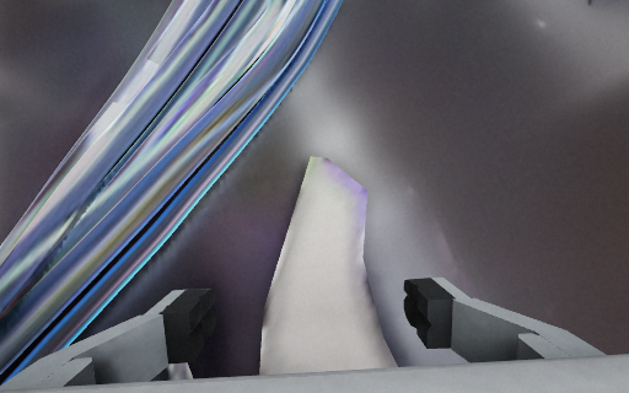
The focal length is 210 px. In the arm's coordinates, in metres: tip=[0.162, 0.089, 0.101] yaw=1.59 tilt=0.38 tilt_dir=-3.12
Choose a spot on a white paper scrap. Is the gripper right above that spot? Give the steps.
White paper scrap: pixel (318, 334)
Going straight down, the gripper lands at: (311, 287)
Offset right in the image ≈ 0.004 m
Offset up in the image ≈ -0.024 m
Image right, in the arm's axes = (cos(yaw), sin(yaw)) = (cos(1.59), sin(1.59)) = (-0.019, 1.000)
Image up, in the arm's axes = (-sin(yaw), cos(yaw)) = (-1.000, -0.019)
Move = offset right · image right + offset up · image up = 0.004 · (-0.019, 1.000) + (-0.024) · (-1.000, -0.019) = (0.024, 0.004) m
New position = tip + move = (0.162, 0.089) + (0.024, 0.004) = (0.186, 0.093) m
Length of the move = √(0.024² + 0.004²) = 0.024 m
Lined up (within 0.02 m)? 0.024 ≥ 0.02, so no
